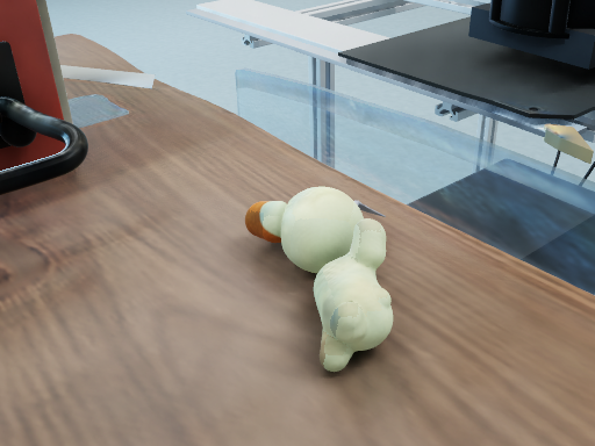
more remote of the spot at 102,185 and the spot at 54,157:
The spot at 102,185.
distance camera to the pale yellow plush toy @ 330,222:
22.5cm.
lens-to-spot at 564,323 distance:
21.4cm.
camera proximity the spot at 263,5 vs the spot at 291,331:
The spot at 291,331.
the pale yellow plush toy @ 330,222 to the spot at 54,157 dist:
10.7cm.
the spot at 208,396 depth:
19.1cm.
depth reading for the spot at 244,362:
20.3cm.
